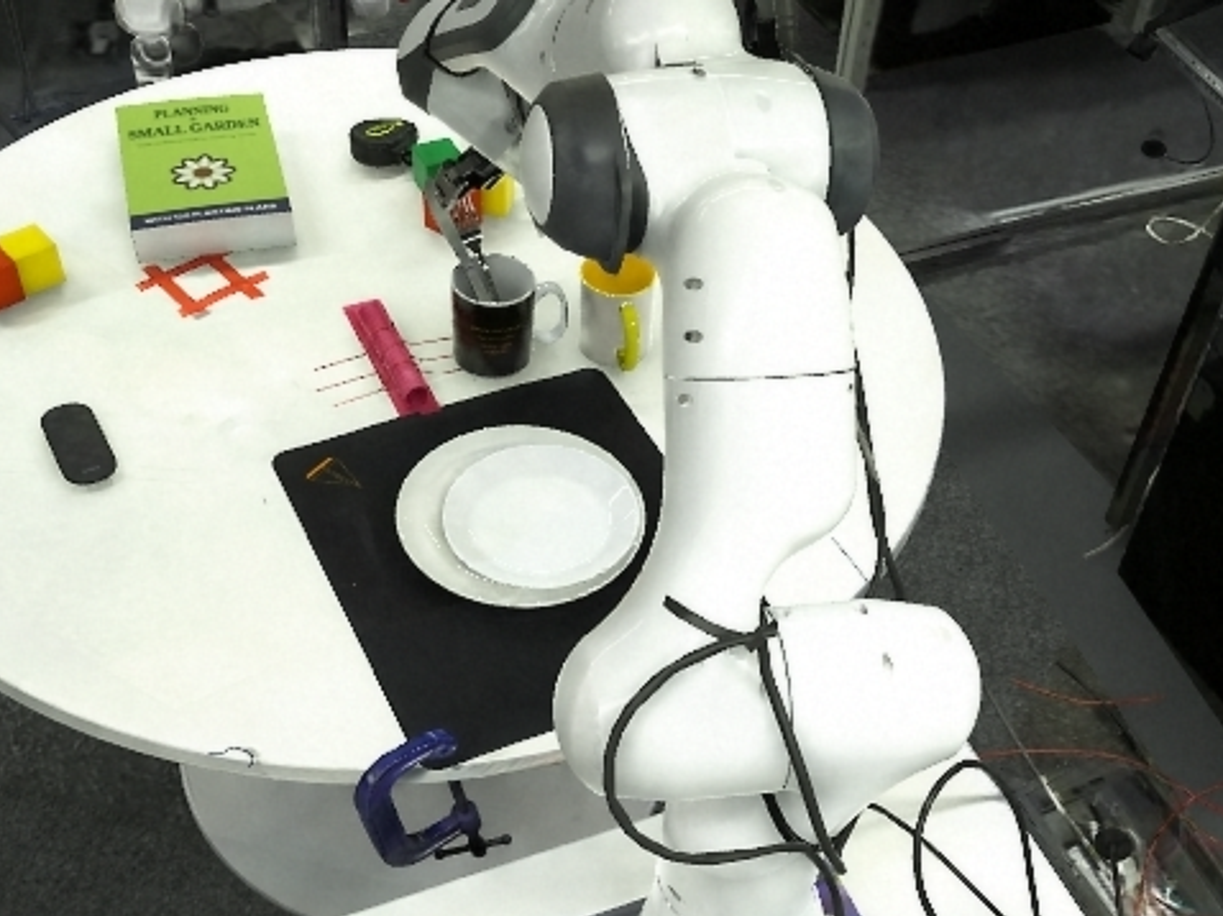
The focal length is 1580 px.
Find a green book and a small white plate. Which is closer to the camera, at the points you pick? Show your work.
Green book: pixel (213, 190), depth ~ 181.6 cm
Small white plate: pixel (543, 489), depth ~ 156.9 cm
Comparison: 156.9 < 181.6
Closer to the camera: small white plate
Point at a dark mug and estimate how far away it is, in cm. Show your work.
Position in the image: (510, 336)
Opposite edges: (509, 255), (509, 376)
Apparent span = 376 - 255 = 121 px
Real span ~ 12.6 cm
Depth = focal length * real span / apparent span = 1580 * 12.6 / 121 = 164.5 cm
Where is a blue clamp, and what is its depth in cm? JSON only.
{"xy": [390, 850], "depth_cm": 143.1}
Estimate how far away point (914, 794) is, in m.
1.349
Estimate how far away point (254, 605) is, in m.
1.470
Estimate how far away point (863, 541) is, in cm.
158.1
